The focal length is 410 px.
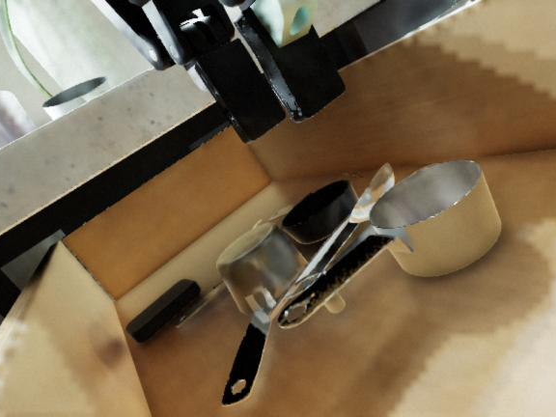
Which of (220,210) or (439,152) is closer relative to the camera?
(439,152)

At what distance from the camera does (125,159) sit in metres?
0.283

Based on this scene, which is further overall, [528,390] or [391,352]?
[391,352]

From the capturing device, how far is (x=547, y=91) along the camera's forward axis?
202 mm

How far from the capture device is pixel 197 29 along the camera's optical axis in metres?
0.158

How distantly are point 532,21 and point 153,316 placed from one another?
30.7 centimetres

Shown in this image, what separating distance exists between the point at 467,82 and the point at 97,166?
0.221m

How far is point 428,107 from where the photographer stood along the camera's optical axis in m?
0.270

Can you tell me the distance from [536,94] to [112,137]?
23.6 cm

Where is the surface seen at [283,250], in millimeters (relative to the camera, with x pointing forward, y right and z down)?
(253, 4, 26)

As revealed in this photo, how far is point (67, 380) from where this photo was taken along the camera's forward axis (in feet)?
0.482

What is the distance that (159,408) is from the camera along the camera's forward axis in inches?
8.81

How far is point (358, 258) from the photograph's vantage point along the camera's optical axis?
17.5cm

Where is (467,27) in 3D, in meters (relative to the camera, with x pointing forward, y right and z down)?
(0.214, 0.102, -0.097)

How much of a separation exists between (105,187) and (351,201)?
6.52 inches

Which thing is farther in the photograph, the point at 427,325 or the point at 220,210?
the point at 220,210

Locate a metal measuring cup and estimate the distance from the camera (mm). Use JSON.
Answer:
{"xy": [261, 256], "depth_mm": 245}

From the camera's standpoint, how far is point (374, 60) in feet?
0.921

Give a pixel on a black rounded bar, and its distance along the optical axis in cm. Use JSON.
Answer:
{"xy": [156, 321], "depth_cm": 31.9}
